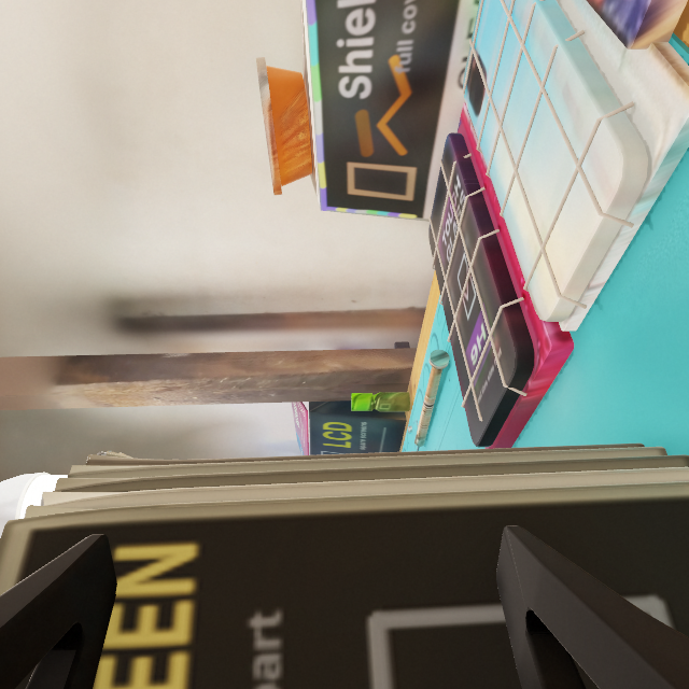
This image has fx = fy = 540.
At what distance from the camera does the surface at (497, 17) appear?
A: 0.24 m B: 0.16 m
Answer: A: 0.24 m
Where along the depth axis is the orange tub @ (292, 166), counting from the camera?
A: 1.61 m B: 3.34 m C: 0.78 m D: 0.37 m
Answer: D: 0.37 m
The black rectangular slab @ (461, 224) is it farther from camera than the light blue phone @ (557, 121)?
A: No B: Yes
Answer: B: Yes
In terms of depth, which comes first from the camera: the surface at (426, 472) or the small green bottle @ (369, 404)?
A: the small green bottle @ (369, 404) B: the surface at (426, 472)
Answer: B: the surface at (426, 472)
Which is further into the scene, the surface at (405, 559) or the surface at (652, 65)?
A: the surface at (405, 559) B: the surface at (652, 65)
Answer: B: the surface at (652, 65)
